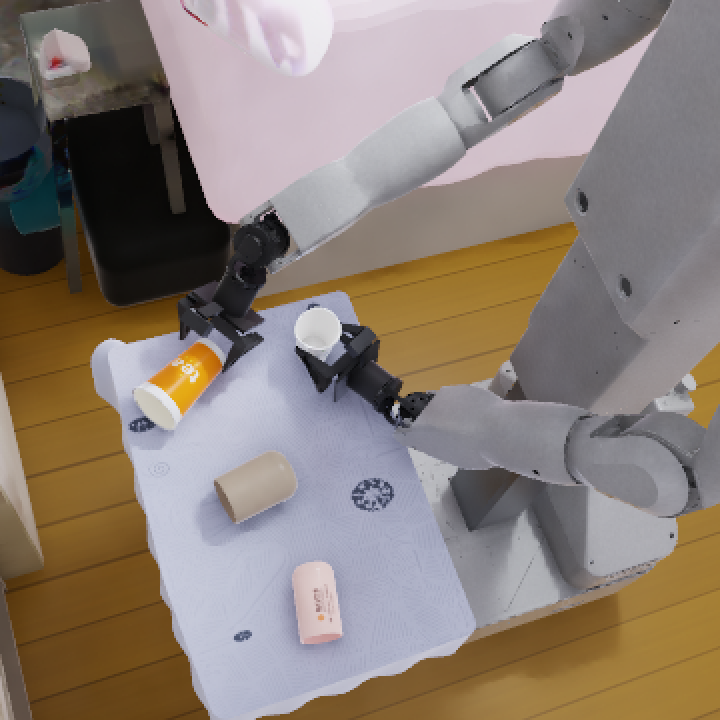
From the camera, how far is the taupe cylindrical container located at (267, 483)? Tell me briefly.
Estimated at 1.52 meters.
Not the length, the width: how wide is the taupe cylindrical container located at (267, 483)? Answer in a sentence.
It's about 0.07 meters across.
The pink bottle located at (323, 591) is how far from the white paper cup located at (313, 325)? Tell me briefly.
Approximately 0.43 meters.
